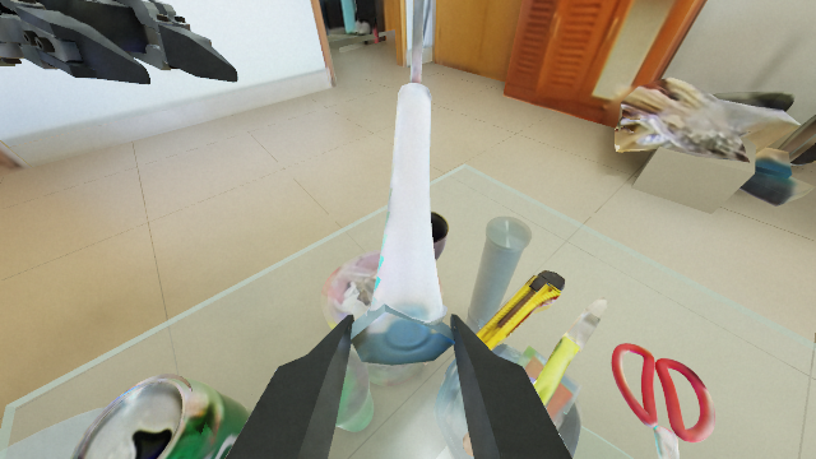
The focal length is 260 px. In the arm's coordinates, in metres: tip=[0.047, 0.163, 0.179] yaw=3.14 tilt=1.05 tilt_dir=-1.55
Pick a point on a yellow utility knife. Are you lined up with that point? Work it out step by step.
Yellow utility knife: pixel (541, 284)
Where the gripper would land if it went straight down: (415, 417)
Gap right in the picture ≈ 0.154 m
Gap up in the picture ≈ 0.127 m
Picture right, in the arm's axes = (cos(yaw), sin(yaw)) = (cos(3.14), sin(3.14)) = (-1.000, 0.002)
Picture up, in the arm's axes = (-sin(yaw), cos(yaw)) = (-0.002, -1.000)
Move = gap right * picture right + gap up * picture up = 0.154 * (-1.000, 0.002) + 0.127 * (-0.002, -1.000) = (-0.154, -0.127) m
Target = tip + move = (0.047, 0.163) + (-0.154, -0.127) = (-0.107, 0.036) m
Distance to move = sqrt((-0.154)^2 + (-0.127)^2) = 0.200 m
Lined up (within 0.02 m)? 0.200 >= 0.02, so no
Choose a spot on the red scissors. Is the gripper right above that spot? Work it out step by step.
Red scissors: pixel (649, 411)
Where the gripper would land if it went straight down: (415, 417)
Gap right in the picture ≈ 0.207 m
Gap up in the picture ≈ 0.001 m
Picture right, in the arm's axes = (cos(yaw), sin(yaw)) = (cos(3.14), sin(3.14)) = (-1.000, 0.002)
Picture up, in the arm's axes = (-sin(yaw), cos(yaw)) = (-0.002, -1.000)
Move = gap right * picture right + gap up * picture up = 0.207 * (-1.000, 0.002) + 0.001 * (-0.002, -1.000) = (-0.207, -0.001) m
Target = tip + move = (0.047, 0.163) + (-0.207, -0.001) = (-0.160, 0.162) m
Distance to move = sqrt((-0.207)^2 + (-0.001)^2) = 0.207 m
Lined up (within 0.02 m)? 0.207 >= 0.02, so no
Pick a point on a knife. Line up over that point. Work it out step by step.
Knife: pixel (573, 343)
Where the gripper would land if it went straight down: (415, 417)
Gap right in the picture ≈ 0.166 m
Gap up in the picture ≈ 0.060 m
Picture right, in the arm's axes = (cos(yaw), sin(yaw)) = (cos(3.14), sin(3.14)) = (-1.000, 0.002)
Picture up, in the arm's axes = (-sin(yaw), cos(yaw)) = (-0.002, -1.000)
Move = gap right * picture right + gap up * picture up = 0.166 * (-1.000, 0.002) + 0.060 * (-0.002, -1.000) = (-0.166, -0.060) m
Target = tip + move = (0.047, 0.163) + (-0.166, -0.060) = (-0.119, 0.103) m
Distance to move = sqrt((-0.166)^2 + (-0.060)^2) = 0.177 m
Lined up before moving (within 0.02 m)? 0.177 >= 0.02, so no
